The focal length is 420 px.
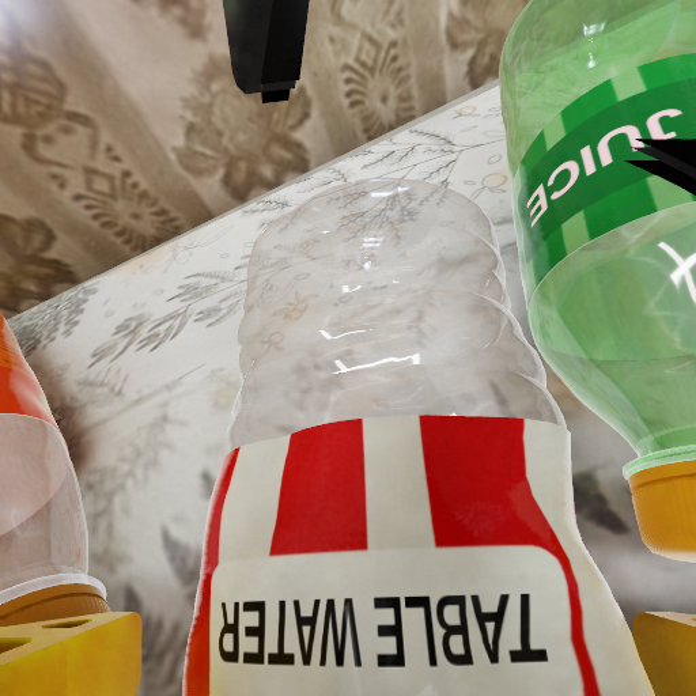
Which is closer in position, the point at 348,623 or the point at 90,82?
the point at 348,623

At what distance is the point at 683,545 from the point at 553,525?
2.0 cm

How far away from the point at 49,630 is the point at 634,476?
0.332ft

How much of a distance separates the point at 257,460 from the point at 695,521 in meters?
0.073

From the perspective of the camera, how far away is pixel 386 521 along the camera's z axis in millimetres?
65

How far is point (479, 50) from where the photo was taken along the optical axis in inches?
8.43

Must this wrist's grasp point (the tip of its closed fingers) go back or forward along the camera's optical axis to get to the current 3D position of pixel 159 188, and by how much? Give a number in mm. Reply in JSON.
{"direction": "forward", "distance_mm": 132}

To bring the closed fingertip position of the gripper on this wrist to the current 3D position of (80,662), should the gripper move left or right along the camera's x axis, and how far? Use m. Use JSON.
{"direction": "left", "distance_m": 0.047}

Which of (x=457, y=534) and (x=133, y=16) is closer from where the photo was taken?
(x=457, y=534)

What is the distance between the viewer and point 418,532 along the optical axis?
0.210 feet

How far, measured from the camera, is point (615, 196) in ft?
0.257

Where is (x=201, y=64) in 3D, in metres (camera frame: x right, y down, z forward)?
(-0.062, -0.121, 0.178)

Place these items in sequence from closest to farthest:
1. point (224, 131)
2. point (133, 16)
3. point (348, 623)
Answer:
point (348, 623) → point (133, 16) → point (224, 131)

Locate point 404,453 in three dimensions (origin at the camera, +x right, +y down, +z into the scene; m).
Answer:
(0.010, 0.018, 0.071)

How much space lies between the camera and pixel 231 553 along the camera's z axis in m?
0.074

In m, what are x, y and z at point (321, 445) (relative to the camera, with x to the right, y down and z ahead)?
(-0.005, 0.018, 0.075)

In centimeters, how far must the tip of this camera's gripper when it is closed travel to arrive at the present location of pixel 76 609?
6.8

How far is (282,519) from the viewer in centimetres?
7.1

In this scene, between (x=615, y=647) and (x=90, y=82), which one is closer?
(x=615, y=647)

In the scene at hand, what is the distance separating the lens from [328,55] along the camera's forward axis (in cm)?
19.2

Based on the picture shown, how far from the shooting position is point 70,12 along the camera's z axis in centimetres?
15.3

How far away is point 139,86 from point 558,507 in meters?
0.213

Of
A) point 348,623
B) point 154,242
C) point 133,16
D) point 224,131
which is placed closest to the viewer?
point 348,623

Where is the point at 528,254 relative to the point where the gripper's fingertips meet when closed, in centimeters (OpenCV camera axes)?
(3.5, -7.9, 2.0)

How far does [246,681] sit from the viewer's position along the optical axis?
2.42 inches

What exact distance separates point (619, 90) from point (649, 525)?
0.087m
